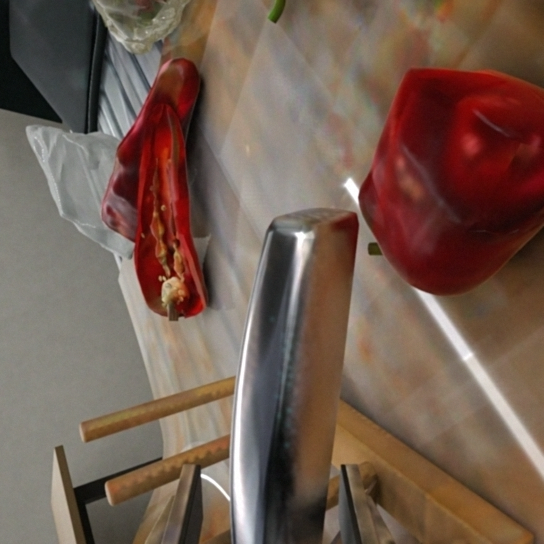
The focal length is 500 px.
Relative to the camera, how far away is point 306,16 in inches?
8.36

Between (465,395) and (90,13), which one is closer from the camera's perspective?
(465,395)

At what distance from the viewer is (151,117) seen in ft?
0.99

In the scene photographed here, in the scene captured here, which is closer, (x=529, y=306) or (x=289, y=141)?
(x=529, y=306)

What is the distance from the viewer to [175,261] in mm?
337

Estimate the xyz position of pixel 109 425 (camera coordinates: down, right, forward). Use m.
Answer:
(0.069, -0.072, 0.223)

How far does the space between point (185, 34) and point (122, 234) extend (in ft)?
0.47

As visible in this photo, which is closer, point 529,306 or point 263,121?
point 529,306

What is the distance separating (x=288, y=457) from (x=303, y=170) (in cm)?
15.1

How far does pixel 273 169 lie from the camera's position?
0.25 meters

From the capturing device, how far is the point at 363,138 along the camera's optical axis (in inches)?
7.64

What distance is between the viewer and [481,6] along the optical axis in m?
0.14

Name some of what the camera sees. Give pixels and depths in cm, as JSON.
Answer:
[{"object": "short red pepper", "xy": [445, 179], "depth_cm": 11.6}, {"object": "silver kitchen cleaver", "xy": [308, 360], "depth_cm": 10.6}, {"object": "cut red pepper", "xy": [159, 280], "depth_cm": 36.0}]

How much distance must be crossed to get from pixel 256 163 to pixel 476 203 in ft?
0.55

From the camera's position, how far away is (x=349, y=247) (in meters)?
0.11

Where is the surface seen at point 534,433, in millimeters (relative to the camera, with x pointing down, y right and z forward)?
(49, 79, 151)

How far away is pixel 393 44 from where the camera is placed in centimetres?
17.5

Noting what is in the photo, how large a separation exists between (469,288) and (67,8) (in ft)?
1.57
